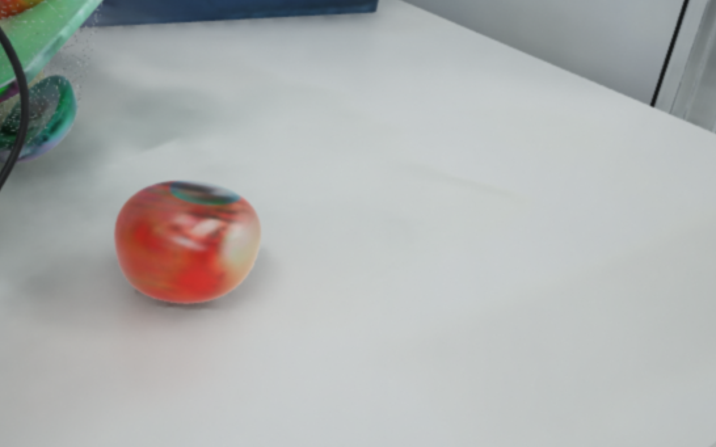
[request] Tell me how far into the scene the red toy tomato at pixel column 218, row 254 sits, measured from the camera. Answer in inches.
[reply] It's roughly 12.4 inches from the lens.
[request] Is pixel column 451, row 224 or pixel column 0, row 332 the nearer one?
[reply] Pixel column 0, row 332 is nearer the lens.
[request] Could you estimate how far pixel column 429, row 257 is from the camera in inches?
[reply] Around 16.2 inches.
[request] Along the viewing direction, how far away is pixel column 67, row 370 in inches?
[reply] Pixel column 67, row 370 sits about 11.7 inches away.
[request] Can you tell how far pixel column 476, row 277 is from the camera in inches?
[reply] It's 15.8 inches away.
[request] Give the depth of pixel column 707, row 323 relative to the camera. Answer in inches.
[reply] I'd estimate 15.7 inches.
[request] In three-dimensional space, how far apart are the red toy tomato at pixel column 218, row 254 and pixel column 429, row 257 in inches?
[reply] That's roughly 5.3 inches.
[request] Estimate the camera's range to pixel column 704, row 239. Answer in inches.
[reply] About 19.0 inches from the camera.
